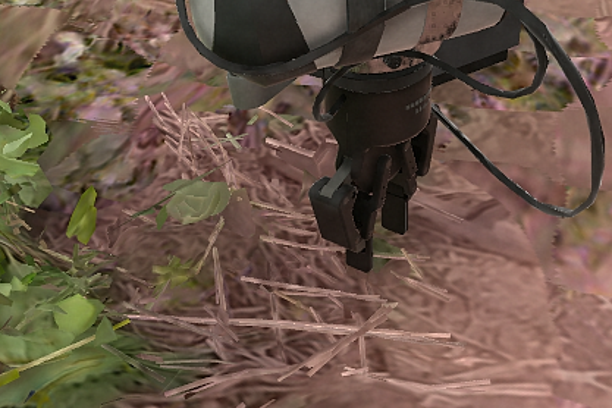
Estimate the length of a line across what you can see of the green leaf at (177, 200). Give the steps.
Physical size ≈ 3.7 cm
Edges: (171, 182), (186, 224)
Apparent size = √((186 - 171)² + (224 - 182)²) = 45 px
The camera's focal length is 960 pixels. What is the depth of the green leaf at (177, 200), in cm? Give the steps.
Depth = focal length × physical size / apparent size = 960 × 3.7 / 45 = 78.9 cm
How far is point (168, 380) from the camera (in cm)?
69.7
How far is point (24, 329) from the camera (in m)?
0.74
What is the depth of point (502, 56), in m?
0.97
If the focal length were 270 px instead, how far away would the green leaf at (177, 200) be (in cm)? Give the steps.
Depth = focal length × physical size / apparent size = 270 × 3.7 / 45 = 22.2 cm
